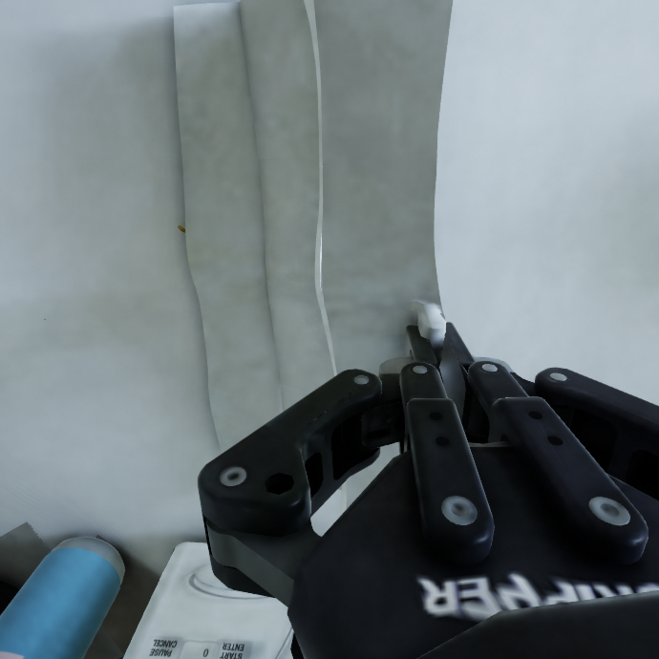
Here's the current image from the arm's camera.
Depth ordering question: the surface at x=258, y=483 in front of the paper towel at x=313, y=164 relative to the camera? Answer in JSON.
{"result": true}
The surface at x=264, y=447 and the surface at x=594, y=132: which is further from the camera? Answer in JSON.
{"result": "surface at x=594, y=132"}
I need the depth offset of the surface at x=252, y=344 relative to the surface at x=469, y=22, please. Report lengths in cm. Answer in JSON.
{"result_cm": 7}
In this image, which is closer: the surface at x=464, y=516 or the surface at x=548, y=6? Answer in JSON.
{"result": "surface at x=464, y=516"}
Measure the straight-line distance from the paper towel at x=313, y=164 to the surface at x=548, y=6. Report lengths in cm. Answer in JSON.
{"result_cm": 14}
